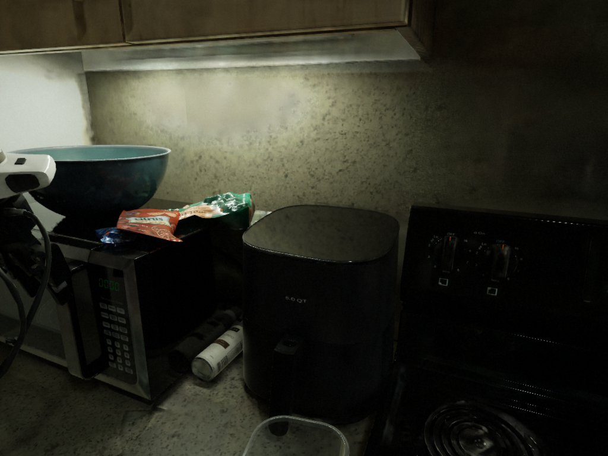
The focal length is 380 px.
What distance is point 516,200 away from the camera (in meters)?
0.688

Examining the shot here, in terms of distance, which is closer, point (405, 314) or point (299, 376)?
point (299, 376)

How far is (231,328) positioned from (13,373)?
419 millimetres

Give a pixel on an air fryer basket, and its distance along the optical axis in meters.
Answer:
(323, 371), 0.598 meters

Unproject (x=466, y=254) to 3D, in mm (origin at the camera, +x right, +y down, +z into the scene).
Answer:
(264, 43, 620)

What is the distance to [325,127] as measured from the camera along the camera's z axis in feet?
2.580

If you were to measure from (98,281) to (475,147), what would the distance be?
0.680m

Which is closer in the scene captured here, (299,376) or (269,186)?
(299,376)

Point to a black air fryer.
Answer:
(351,253)

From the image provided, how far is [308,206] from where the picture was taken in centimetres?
79.2

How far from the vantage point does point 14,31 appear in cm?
64.3

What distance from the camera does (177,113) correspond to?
3.005 ft

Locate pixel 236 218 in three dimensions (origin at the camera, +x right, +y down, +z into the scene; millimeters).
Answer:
(-130, -19, 731)

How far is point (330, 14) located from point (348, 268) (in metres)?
0.325

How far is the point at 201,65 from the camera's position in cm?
85.4

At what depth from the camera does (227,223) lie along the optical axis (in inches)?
29.04

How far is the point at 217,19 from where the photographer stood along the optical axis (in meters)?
0.500

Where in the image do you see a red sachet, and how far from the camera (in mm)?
[151, 225], 641 mm

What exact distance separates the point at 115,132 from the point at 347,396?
86.7 centimetres

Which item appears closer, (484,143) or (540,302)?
(540,302)
